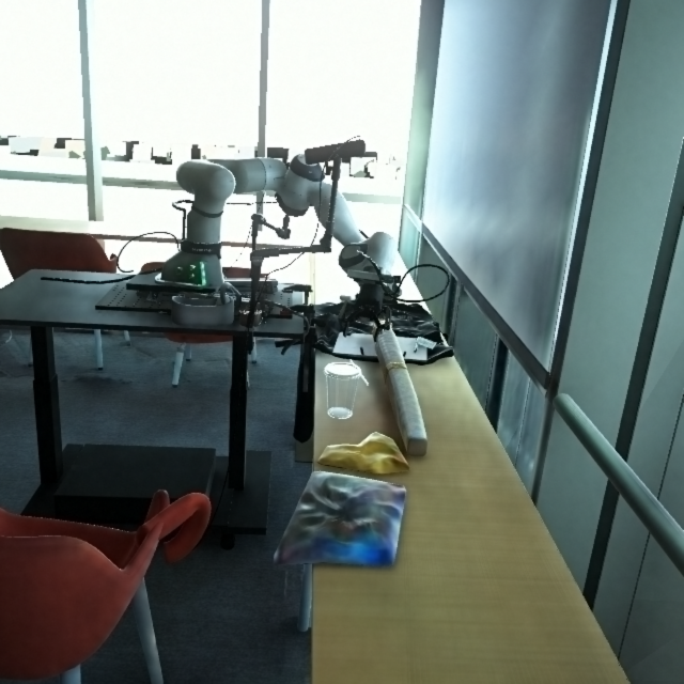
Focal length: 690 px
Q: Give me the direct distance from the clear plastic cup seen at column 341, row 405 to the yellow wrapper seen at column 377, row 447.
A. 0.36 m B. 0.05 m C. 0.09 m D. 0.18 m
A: D. 0.18 m
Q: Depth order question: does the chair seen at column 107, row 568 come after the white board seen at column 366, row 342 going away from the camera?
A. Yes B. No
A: B. No
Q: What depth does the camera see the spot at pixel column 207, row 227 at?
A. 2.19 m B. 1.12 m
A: A. 2.19 m
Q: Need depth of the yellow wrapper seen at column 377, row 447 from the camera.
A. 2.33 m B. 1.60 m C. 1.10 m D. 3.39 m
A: B. 1.60 m
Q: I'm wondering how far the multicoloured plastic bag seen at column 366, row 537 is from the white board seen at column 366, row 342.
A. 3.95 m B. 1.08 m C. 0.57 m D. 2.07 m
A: B. 1.08 m
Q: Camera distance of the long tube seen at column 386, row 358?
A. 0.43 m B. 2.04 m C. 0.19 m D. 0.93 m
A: B. 2.04 m
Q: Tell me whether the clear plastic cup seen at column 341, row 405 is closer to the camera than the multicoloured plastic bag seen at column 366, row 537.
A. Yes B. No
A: B. No
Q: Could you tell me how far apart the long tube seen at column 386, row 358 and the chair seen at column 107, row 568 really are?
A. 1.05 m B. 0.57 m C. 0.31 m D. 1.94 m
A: A. 1.05 m
